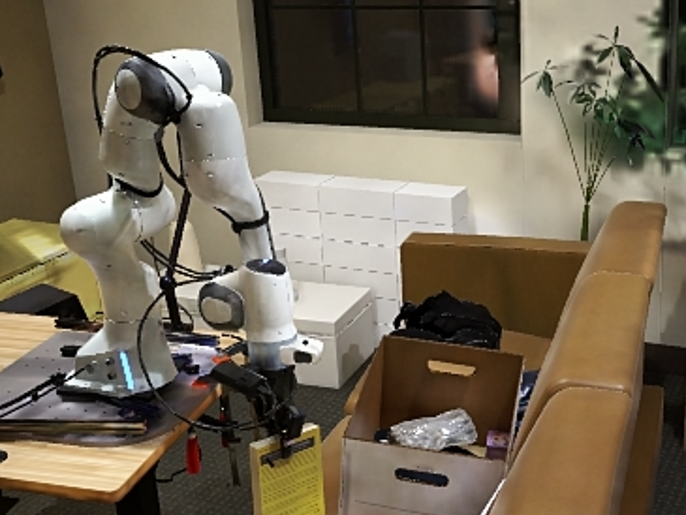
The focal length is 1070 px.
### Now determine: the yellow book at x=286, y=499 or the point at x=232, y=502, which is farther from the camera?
the point at x=232, y=502

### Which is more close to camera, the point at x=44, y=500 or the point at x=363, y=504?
the point at x=363, y=504

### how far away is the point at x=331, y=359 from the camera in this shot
12.3ft

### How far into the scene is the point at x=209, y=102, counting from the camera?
5.9ft

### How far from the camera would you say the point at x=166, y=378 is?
7.0ft

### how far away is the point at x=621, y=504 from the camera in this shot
8.1ft

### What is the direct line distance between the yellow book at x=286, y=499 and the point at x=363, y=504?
0.6ft

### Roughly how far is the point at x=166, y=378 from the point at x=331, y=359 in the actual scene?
5.4ft

